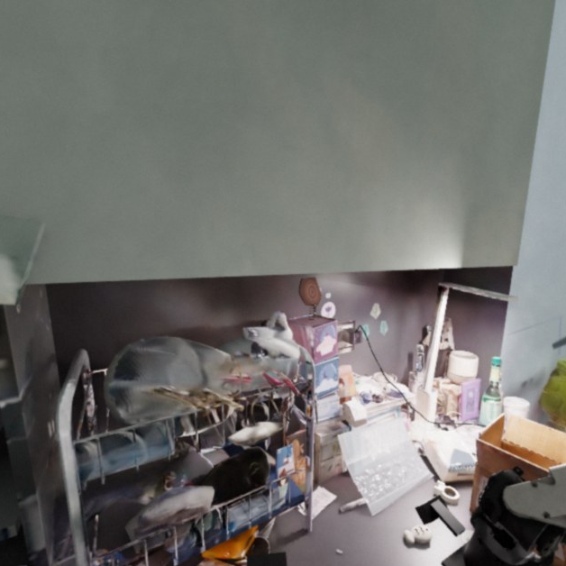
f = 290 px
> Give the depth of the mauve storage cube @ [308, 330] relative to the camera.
66.3cm.
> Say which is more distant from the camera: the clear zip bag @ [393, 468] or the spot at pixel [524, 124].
The spot at pixel [524, 124].
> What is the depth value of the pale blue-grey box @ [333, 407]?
68.9cm.
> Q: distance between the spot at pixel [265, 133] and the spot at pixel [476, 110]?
56.0cm.
